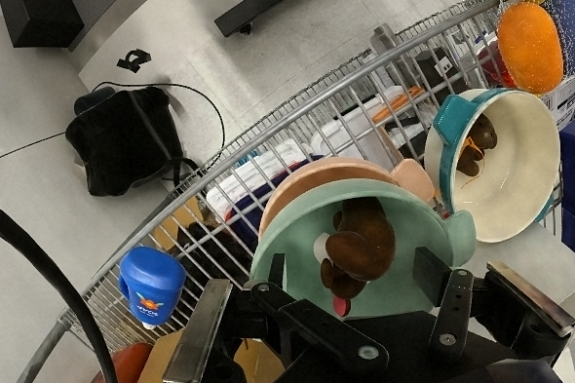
Input: Tell me whether the blue soap bottle is left or right of the end effector. Return JSON.
Output: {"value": "left"}
Input: Vertical misalignment, gripper frame, to the blue soap bottle: how much and which way (inches)? Return JSON. Count down as positive.
Output: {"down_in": 2.3}
Input: Where along the depth axis is the blue soap bottle, counting from the camera (inches)? Return JSON.
Output: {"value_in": 8.8}
